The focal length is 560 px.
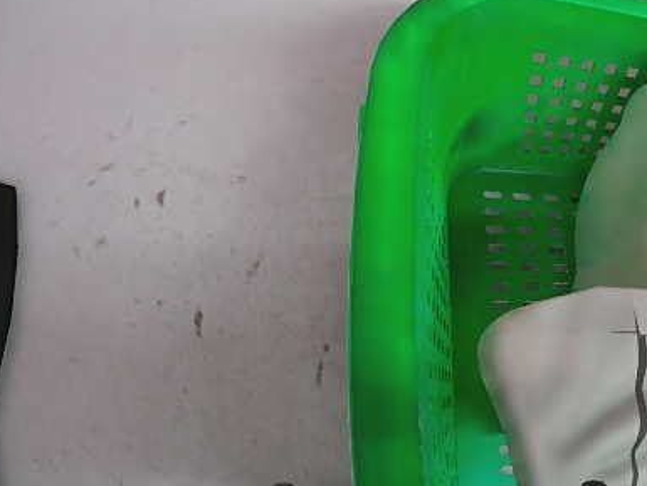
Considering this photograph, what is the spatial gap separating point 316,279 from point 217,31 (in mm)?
150

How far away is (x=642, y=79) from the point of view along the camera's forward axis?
199 millimetres

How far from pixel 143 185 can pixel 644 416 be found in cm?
22.7

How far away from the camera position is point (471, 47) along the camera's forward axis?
18.7 cm

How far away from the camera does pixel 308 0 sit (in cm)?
29.7

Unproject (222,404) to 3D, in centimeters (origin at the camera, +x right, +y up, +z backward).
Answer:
(-4.3, -6.6, -22.4)

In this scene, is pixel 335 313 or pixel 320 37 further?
pixel 320 37

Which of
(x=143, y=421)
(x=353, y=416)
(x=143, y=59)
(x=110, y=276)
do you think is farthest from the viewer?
(x=143, y=59)

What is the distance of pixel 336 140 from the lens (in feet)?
0.872

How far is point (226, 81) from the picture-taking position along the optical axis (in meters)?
0.277

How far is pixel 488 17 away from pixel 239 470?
7.79 inches

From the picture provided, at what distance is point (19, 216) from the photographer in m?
0.252

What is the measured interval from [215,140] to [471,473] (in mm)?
190

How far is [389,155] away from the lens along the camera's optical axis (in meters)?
0.147

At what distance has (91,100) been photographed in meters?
0.274

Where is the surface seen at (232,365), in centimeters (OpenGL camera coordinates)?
(-3.9, -5.1, -23.0)

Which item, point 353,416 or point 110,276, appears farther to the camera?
point 110,276
